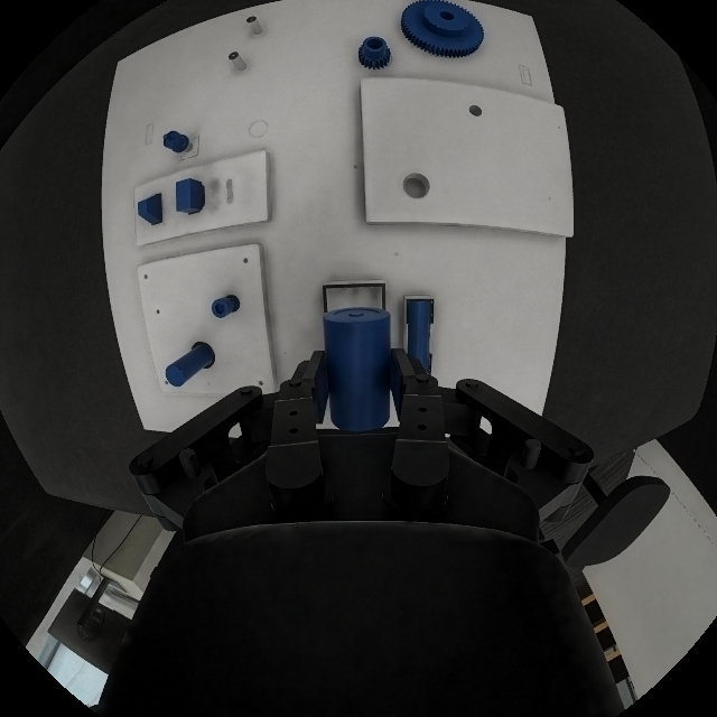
1. Which one's nearer, the large blue cylinder near (353, 357) or the monitor near (102, 586)?
The large blue cylinder
2. distance camera the spot at (253, 410)
Measure in centimetres.
Approximately 10.5 centimeters
3. What's the z-distance of the dark rounded slab near (587, 542) from the camera? Measure in centimetres.
Approximately 73.1 centimeters
4. Give the depth of the spot at (243, 455) relative to the camera. Measure in centimetres.
Approximately 10.4 centimeters
5. I need to know: is the spot at (226, 158) over 10 centimeters from the camera? Write 1 for yes and 0 for no.
1
6. As seen in the photo, which lies farther from the camera: the spot at (231, 96) or the spot at (580, 391)?
The spot at (580, 391)
